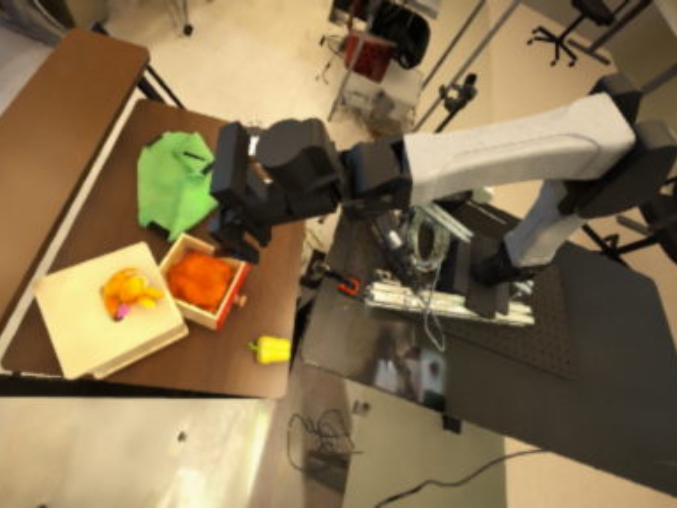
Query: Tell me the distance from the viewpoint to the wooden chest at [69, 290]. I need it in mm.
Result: About 343 millimeters.
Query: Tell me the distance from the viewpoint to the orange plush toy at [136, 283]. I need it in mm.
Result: About 355 millimeters.
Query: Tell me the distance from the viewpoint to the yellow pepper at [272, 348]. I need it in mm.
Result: About 487 millimeters.
